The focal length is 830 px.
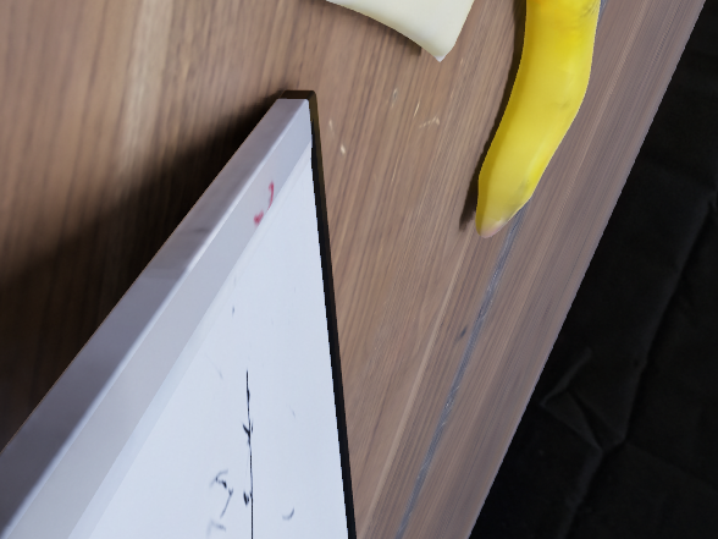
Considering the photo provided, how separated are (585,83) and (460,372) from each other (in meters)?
0.270

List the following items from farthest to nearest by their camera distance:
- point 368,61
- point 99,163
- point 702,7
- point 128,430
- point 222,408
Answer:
point 702,7
point 368,61
point 99,163
point 222,408
point 128,430

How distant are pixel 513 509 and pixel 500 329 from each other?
1.369 ft

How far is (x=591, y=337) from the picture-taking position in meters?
0.869

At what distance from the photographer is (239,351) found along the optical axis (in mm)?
220

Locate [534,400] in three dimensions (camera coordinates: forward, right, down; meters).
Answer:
(0.929, 0.197, 0.147)

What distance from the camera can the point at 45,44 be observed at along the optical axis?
20.1 centimetres

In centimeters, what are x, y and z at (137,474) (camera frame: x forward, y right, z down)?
(16.3, -4.3, 4.0)

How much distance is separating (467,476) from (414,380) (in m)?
0.316

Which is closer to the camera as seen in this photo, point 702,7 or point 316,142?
point 316,142

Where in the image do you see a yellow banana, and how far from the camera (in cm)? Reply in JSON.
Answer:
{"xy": [536, 88], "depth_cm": 42.7}

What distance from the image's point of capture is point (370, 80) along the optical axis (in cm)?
32.8

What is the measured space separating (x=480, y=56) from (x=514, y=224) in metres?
0.189

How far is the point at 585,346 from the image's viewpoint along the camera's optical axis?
0.875 metres

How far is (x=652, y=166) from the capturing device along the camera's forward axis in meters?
0.786

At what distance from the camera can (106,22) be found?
0.212 meters

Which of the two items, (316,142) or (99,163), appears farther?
(316,142)

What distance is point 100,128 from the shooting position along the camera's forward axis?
227 mm
